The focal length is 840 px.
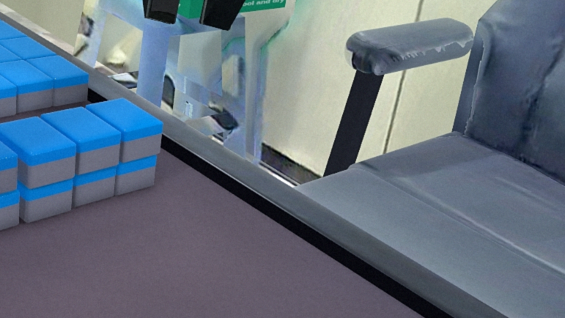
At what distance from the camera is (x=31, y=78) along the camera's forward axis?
72.6 centimetres

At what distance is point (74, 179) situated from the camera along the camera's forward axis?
58.8 centimetres

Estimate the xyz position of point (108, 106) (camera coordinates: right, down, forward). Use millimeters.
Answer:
(-131, -40, 634)

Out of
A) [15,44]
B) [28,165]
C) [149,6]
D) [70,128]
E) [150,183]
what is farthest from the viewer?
[15,44]

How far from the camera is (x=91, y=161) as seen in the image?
23.18 inches

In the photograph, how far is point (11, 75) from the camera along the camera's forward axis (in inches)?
28.57

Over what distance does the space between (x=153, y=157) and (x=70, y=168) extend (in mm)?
76

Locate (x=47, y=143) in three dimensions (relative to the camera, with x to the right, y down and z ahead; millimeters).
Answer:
(-158, -10, 563)

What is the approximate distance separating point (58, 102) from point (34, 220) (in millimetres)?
199

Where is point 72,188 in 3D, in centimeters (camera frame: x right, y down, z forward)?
(-14.8, 2.1, 59.2)

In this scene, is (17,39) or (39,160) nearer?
(39,160)

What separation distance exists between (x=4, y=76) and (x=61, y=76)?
0.159 ft

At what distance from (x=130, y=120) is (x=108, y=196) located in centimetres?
5.8

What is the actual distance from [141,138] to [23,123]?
0.083 meters

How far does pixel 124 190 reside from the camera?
62.6cm

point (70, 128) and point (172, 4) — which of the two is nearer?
point (70, 128)

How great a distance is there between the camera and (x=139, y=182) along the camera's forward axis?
634 millimetres

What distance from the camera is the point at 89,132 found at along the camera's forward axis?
588 millimetres

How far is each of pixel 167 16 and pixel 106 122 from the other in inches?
5.28

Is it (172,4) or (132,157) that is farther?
(172,4)

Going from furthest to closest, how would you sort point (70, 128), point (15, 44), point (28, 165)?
point (15, 44) → point (70, 128) → point (28, 165)

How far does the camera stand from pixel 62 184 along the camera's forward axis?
0.578 meters

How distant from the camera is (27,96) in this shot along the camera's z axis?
2.366ft
